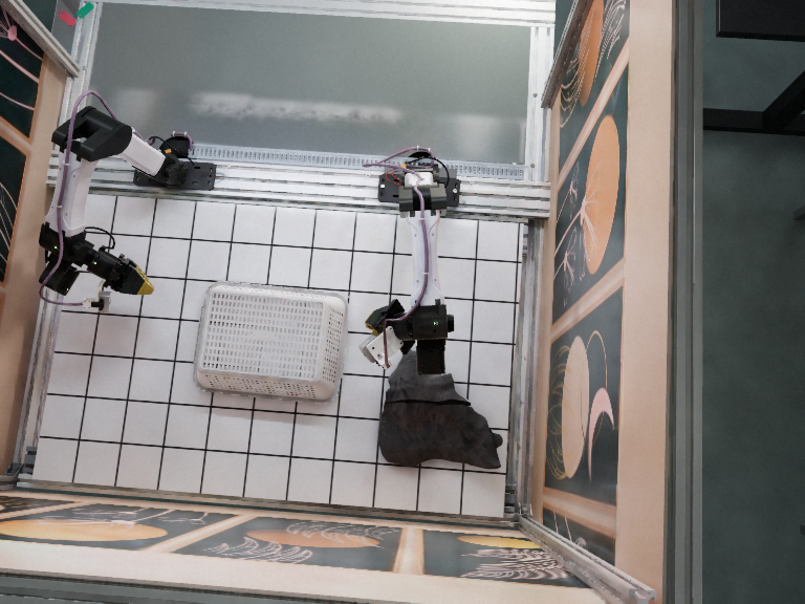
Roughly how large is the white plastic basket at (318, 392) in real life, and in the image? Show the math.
Real size ~ 35.8 cm
Edge pixels: (197, 334), (345, 349)
Apparent size = sqrt((345 - 197)**2 + (349 - 334)**2) = 149 px
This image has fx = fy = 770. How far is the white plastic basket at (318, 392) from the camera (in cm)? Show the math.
Distance = focal length * real size / apparent size = 770 * 35.8 / 149 = 185.0 cm
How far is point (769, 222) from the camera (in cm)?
267.3
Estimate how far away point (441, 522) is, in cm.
250.3
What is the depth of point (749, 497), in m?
2.498
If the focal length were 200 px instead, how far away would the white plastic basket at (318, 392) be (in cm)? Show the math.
Distance = focal length * real size / apparent size = 200 * 35.8 / 149 = 48.1 cm
